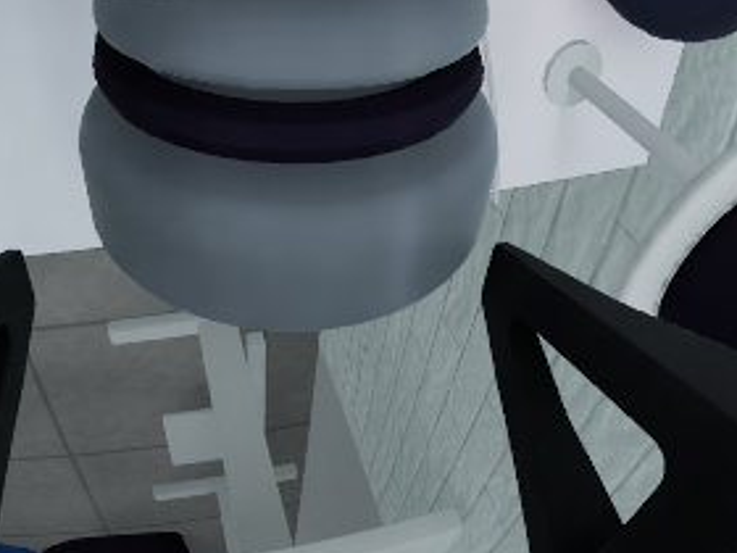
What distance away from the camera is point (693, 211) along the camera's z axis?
0.15m

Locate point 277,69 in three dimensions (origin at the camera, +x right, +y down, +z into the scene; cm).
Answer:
(-1.2, -2.9, 8.5)

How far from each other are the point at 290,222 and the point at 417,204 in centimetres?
2.2

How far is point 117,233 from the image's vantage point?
11.0cm

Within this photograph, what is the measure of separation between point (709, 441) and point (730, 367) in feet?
0.04

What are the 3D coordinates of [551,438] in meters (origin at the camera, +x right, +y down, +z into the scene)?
(0.033, 0.029, 0.107)

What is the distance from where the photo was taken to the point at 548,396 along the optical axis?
0.11m

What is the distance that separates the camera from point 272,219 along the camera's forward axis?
98mm

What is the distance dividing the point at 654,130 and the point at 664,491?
28.1 centimetres

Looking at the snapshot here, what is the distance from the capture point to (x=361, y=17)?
84 millimetres

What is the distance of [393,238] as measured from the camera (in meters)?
0.10

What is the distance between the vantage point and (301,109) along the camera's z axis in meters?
0.09

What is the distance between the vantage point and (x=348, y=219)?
0.329ft
